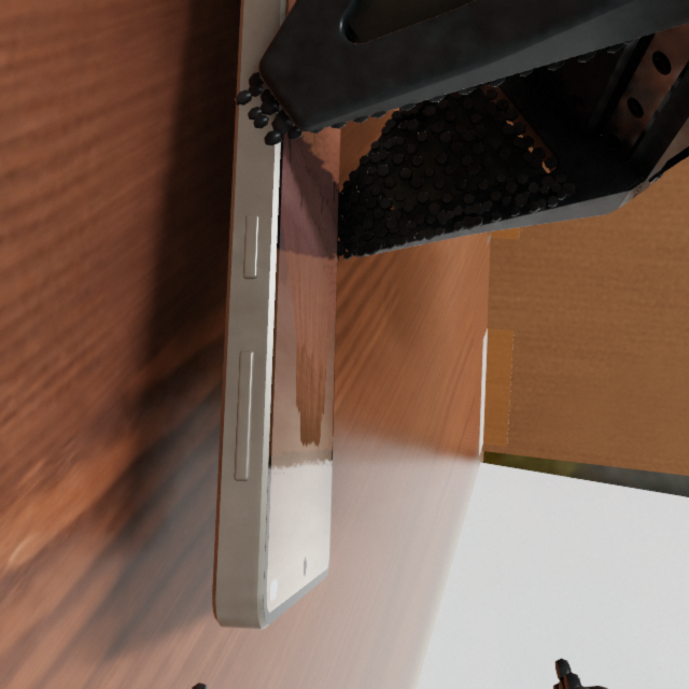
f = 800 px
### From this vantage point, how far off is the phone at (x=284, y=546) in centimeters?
14.1 cm.

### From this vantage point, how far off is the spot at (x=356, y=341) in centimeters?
30.5 cm.

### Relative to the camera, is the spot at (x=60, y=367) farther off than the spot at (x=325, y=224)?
No.

